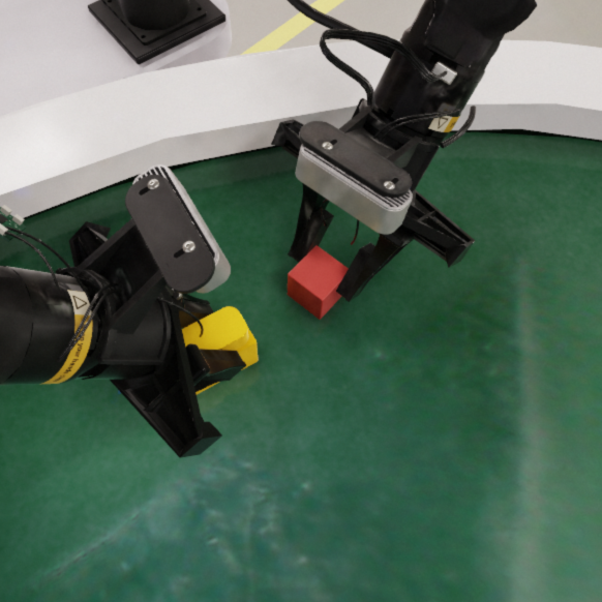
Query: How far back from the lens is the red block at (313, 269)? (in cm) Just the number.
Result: 48.1
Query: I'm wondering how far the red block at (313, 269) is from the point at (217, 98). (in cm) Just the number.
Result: 18.8
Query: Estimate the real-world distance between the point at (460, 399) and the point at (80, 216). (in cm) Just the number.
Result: 35.3
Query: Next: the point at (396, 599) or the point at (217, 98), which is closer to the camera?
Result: point at (396, 599)
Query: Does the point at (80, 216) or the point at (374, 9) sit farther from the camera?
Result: point at (374, 9)
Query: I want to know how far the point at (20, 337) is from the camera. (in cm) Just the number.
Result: 27.2
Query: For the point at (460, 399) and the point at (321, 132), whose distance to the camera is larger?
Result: point at (460, 399)
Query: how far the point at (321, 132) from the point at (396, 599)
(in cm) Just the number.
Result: 30.6
